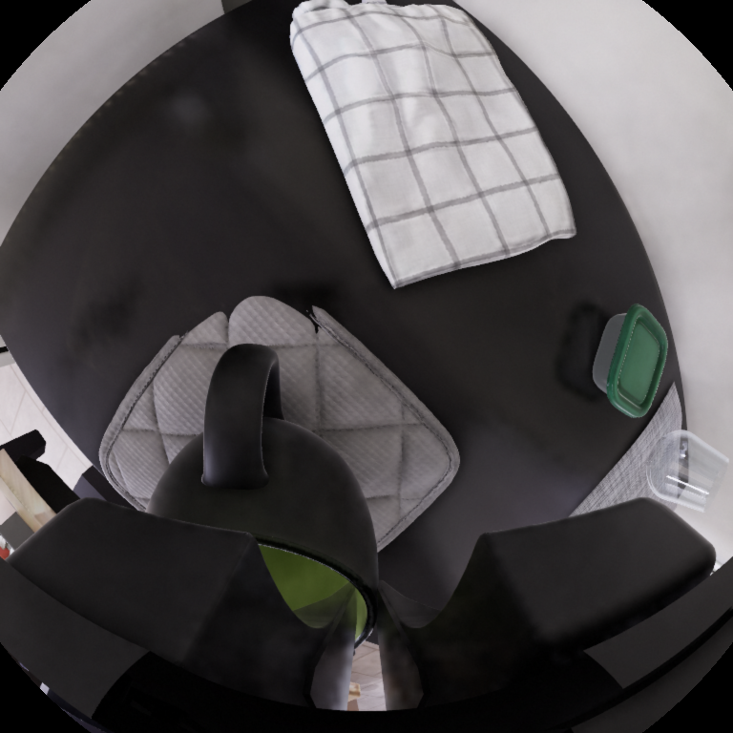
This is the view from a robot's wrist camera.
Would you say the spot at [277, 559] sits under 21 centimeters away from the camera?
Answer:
yep
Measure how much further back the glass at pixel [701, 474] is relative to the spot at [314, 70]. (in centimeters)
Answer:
about 5.3 centimeters
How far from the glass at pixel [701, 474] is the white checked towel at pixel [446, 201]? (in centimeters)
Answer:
about 38.5 centimeters
